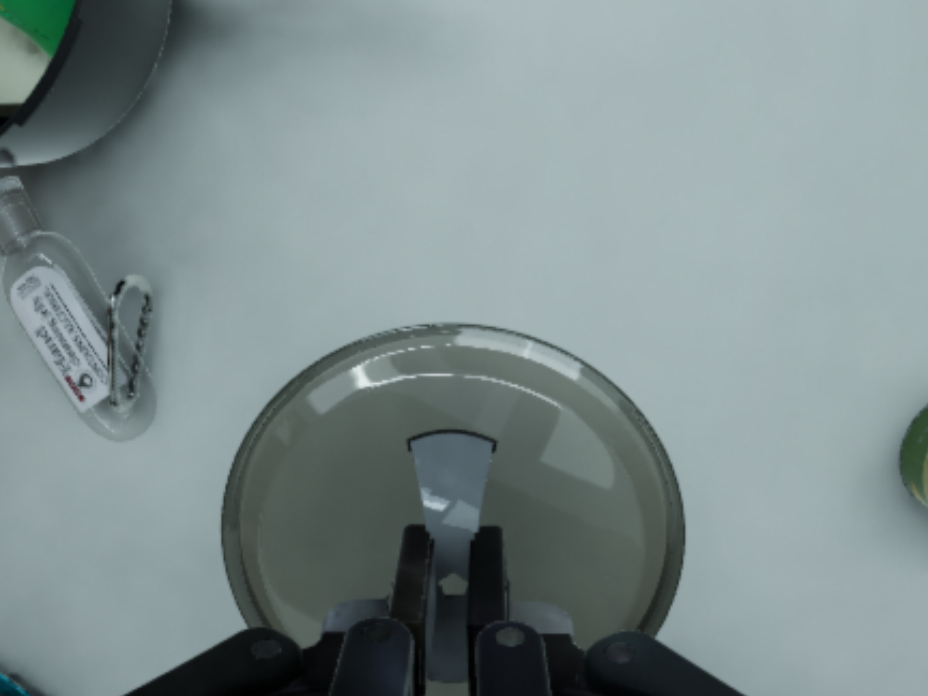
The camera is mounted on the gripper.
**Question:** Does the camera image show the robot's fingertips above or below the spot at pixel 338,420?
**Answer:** below

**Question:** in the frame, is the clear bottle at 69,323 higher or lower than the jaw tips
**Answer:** higher

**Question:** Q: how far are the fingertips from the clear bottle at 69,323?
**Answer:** 0.154m

